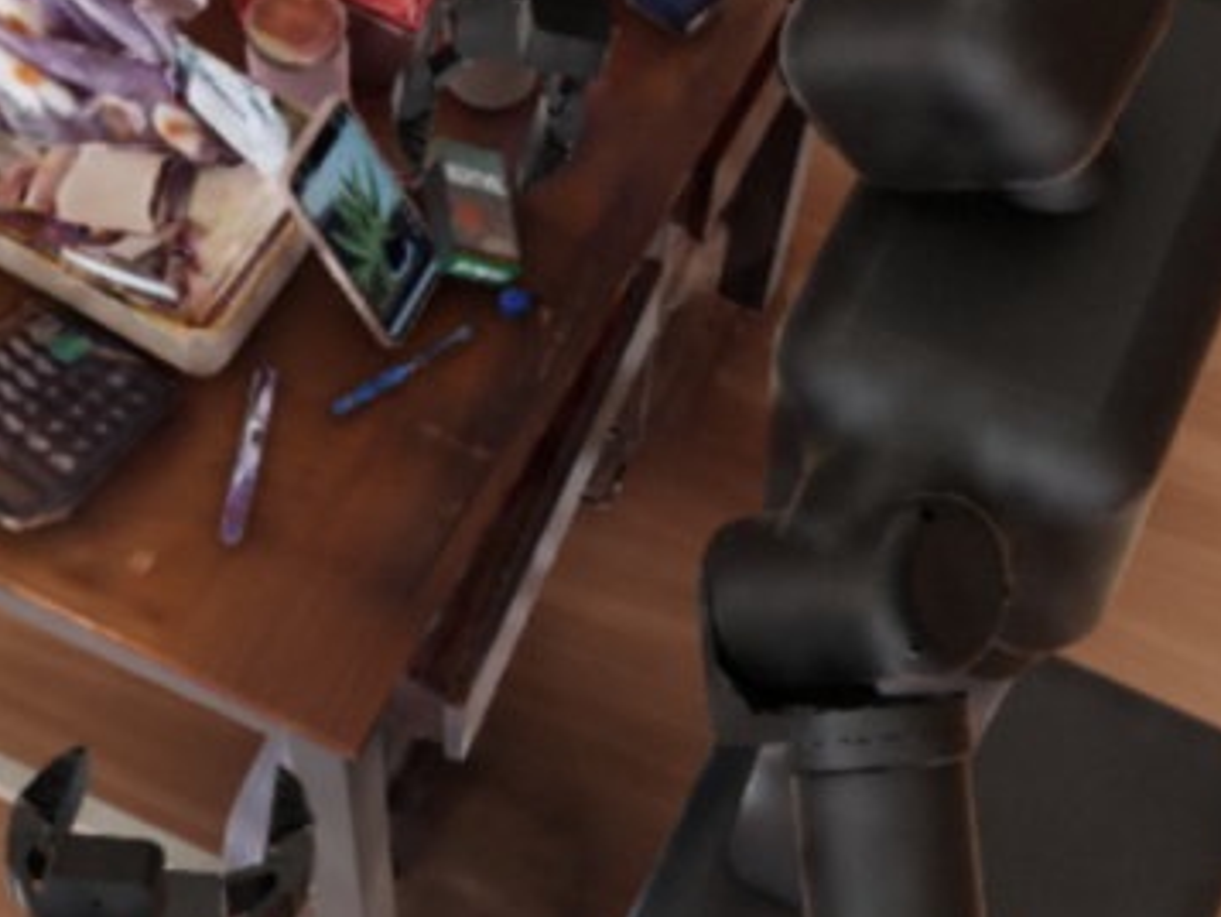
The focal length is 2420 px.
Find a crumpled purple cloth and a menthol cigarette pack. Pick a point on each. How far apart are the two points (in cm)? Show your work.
Crumpled purple cloth: at (63, 22), depth ~ 155.0 cm
Menthol cigarette pack: at (483, 227), depth ~ 162.1 cm
Offset in the image plane ~ 28.9 cm
Depth offset = 162.1 - 155.0 = 7.1 cm
Distance = sqrt(offset in the image plane**2 + depth offset**2) = sqrt(28.9**2 + 7.1**2) = 29.8 cm
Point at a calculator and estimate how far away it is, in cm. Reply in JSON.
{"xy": [18, 395], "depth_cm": 153.2}
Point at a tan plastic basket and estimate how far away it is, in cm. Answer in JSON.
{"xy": [237, 316], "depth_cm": 148.3}
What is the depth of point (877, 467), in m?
1.130
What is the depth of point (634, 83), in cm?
173.3
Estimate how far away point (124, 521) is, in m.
1.526
